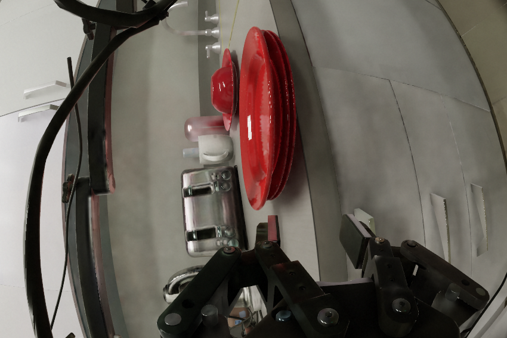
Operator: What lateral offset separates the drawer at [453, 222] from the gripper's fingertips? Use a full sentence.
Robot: The side offset from the fingertips to the drawer at [453, 222] works out to 34.8 centimeters right.
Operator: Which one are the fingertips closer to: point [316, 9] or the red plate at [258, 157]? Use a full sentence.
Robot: Of the red plate at [258, 157] and point [316, 9], the fingertips are closer to the red plate at [258, 157].
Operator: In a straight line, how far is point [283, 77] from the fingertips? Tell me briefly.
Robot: The distance separating point [283, 77] from the fingertips is 15.7 centimeters.
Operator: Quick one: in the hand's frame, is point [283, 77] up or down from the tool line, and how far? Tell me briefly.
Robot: Move the gripper 11.6 centimeters up.
